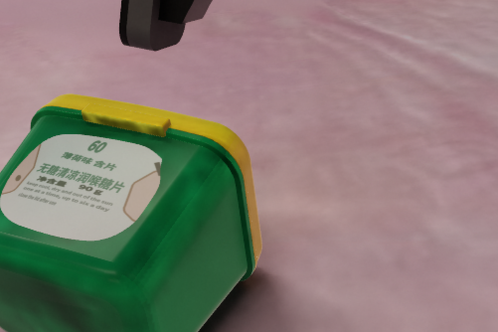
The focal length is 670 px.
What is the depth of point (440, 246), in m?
0.28
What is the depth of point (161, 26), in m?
0.14
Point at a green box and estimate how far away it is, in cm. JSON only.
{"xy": [154, 232], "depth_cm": 20.5}
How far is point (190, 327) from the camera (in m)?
0.23
